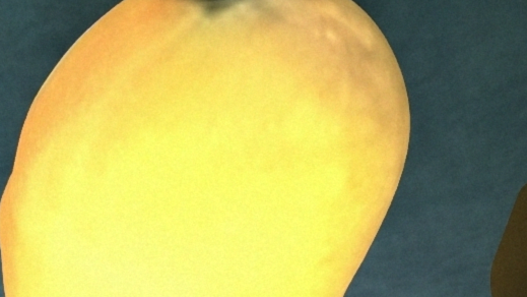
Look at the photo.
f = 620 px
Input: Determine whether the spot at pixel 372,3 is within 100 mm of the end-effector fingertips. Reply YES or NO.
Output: NO
